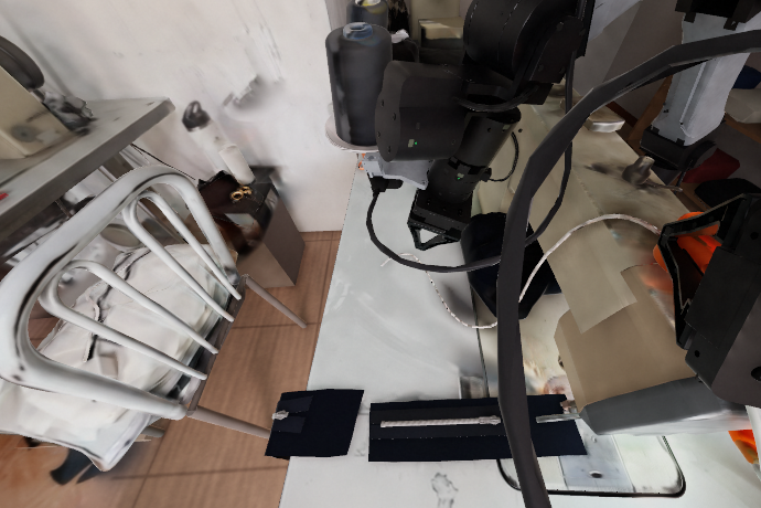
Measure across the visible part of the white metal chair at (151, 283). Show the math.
Actual span ~ 45.5 cm
Endpoints: (124, 407), (176, 170)
Span in pixels = sqrt((176 - 124)**2 + (407 - 170)**2) = 243 px
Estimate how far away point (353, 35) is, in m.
0.29
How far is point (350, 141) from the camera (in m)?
0.40
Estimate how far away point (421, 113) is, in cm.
19.6
